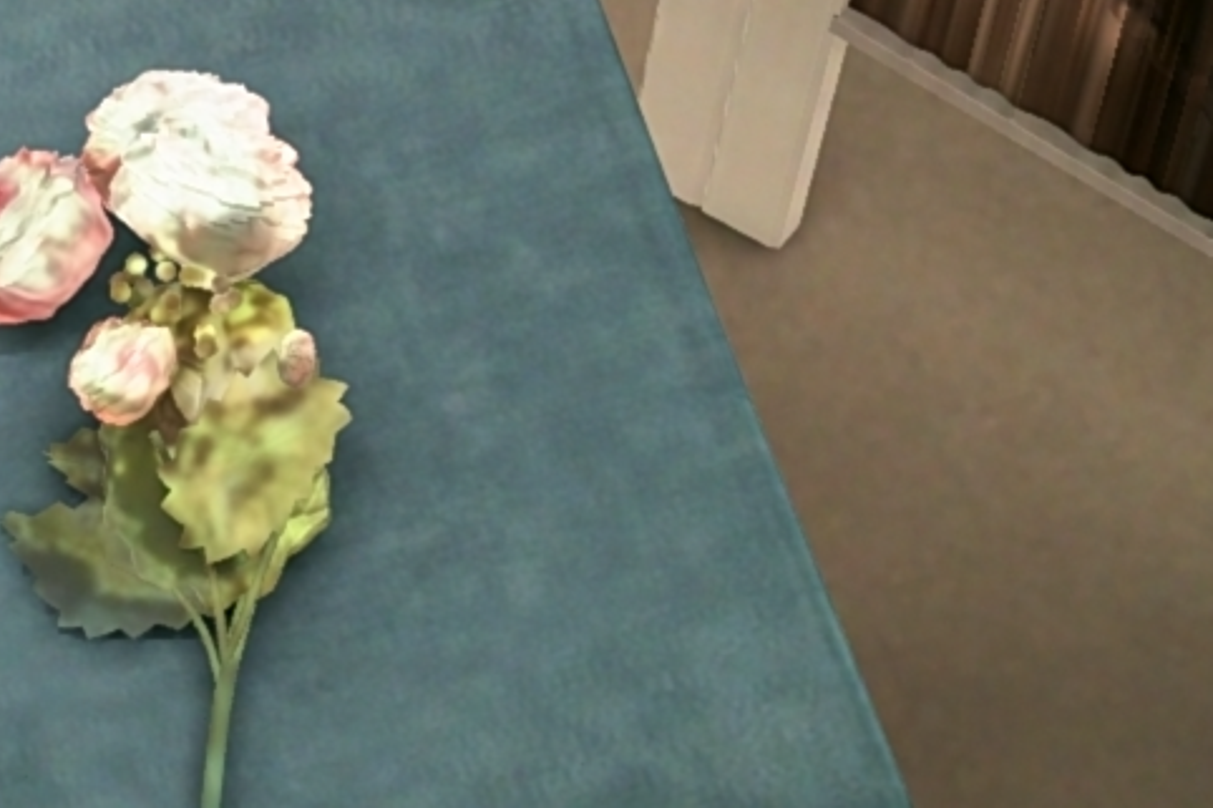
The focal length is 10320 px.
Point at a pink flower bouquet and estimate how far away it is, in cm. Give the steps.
Location: (235, 411)
Endpoints: (113, 91), (223, 771)
Size in the image = √((223 - 113)² + (771 - 91)²) = 689 px
Actual size ≈ 22.1 cm
Depth = focal length · actual size / size in the image = 10320 · 22.1 / 689 = 331.0 cm
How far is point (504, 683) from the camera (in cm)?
333.0
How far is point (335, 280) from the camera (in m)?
3.385
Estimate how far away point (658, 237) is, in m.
3.393
